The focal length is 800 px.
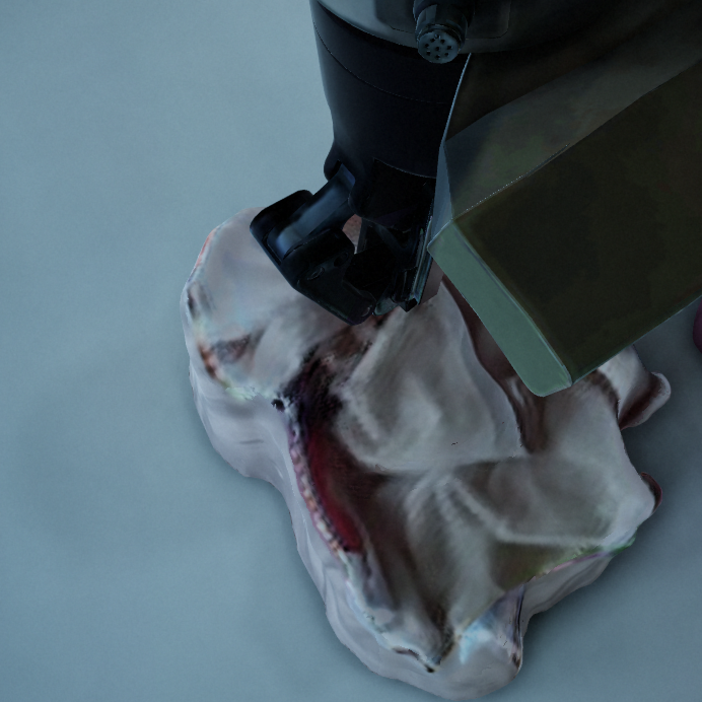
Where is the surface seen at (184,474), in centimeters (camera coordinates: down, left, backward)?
(5.6, 7.6, -36.3)

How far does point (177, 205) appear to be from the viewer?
1.388 feet

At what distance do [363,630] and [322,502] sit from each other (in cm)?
4.9

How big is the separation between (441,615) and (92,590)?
0.153 metres

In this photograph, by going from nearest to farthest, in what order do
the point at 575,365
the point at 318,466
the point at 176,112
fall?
the point at 575,365 < the point at 318,466 < the point at 176,112

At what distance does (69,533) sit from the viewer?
357 millimetres

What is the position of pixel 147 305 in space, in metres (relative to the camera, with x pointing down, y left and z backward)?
(-0.023, 0.102, -0.400)

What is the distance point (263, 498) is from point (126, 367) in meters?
0.096

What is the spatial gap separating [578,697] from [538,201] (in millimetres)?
239

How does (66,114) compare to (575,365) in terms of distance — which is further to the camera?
(66,114)

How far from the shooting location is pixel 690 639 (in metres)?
0.314

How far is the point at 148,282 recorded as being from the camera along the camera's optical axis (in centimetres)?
40.6

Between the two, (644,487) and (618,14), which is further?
(644,487)

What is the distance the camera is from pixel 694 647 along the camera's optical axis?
313 mm

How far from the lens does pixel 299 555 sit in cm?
34.3

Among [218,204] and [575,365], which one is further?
[218,204]

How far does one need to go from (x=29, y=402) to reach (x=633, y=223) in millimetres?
321

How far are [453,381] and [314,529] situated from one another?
0.078 metres

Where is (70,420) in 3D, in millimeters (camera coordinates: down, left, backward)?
(33, 133, -380)

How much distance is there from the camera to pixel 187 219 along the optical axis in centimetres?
41.9

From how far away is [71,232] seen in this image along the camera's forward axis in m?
0.423

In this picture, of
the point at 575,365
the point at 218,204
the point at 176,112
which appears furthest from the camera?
the point at 176,112

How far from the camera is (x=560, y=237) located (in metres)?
0.142
